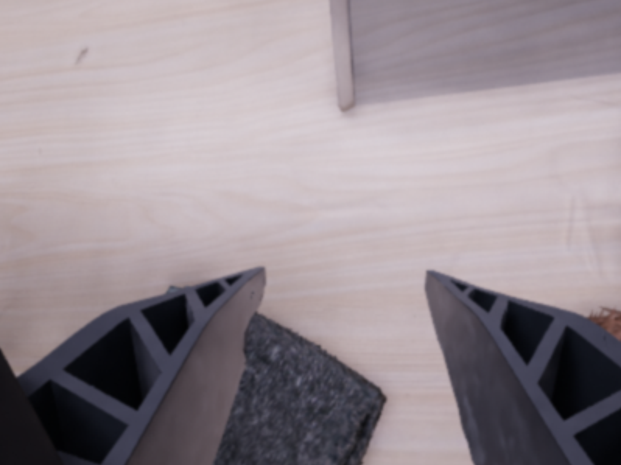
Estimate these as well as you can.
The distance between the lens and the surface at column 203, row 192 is 34.3 cm.
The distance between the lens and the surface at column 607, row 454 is 6.1 cm.
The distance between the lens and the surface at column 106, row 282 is 34.1 cm.
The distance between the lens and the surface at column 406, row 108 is 32.4 cm.
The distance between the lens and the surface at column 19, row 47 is 43.0 cm.
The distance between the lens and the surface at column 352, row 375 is 27.7 cm.
